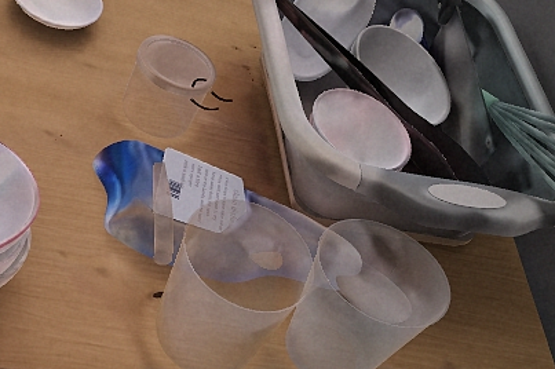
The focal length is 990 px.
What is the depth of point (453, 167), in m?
0.887
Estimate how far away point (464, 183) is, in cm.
79.9
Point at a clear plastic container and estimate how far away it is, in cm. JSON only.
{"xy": [212, 274], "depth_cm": 76.8}
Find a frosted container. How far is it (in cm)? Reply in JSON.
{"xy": [400, 266], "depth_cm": 75.8}
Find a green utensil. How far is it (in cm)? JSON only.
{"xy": [510, 121], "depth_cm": 93.0}
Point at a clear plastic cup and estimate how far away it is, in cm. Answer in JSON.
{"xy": [145, 94], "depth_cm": 84.8}
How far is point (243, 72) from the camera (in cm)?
98.6
